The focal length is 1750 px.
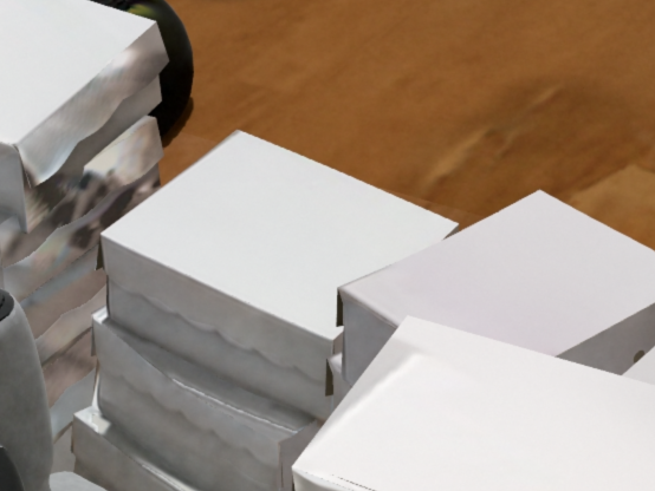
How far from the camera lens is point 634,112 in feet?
6.556

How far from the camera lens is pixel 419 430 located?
698mm

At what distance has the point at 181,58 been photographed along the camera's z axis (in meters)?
1.956

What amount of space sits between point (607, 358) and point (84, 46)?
477 mm

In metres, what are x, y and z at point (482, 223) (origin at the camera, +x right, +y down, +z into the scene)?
(0.092, -0.013, 1.040)

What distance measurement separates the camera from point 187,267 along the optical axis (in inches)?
44.53

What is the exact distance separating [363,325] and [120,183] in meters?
0.349

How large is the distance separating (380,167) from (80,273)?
2.286ft

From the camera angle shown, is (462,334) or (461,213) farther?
(461,213)

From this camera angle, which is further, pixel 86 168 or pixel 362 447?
pixel 86 168

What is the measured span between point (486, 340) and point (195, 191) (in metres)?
0.478

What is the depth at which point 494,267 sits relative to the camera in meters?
0.997

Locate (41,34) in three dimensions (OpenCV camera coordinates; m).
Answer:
(-0.204, -0.151, 1.247)

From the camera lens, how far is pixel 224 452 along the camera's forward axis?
1.136 meters

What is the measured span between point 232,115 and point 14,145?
890 millimetres

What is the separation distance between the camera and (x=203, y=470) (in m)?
1.160

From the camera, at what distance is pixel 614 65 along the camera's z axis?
6.880 ft

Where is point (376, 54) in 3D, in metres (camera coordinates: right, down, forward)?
(0.060, -0.234, 2.139)

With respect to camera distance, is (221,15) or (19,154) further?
(221,15)

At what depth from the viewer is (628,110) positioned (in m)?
2.003

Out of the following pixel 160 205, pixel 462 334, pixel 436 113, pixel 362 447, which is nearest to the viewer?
pixel 362 447

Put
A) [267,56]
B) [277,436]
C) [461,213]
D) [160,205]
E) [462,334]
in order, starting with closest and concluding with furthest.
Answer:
[462,334] < [277,436] < [160,205] < [461,213] < [267,56]

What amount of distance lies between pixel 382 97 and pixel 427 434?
137.5 cm
